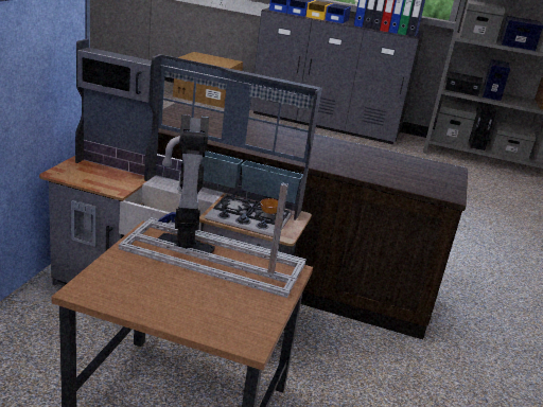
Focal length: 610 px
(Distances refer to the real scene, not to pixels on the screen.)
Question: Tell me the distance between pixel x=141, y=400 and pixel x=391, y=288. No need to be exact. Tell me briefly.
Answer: Around 1.2 metres.

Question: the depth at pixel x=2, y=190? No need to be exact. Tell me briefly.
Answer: About 2.3 metres from the camera.

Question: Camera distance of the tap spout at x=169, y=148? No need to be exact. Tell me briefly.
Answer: Roughly 2.4 metres.

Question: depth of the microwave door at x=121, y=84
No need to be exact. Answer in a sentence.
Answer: It's about 2.4 metres away.

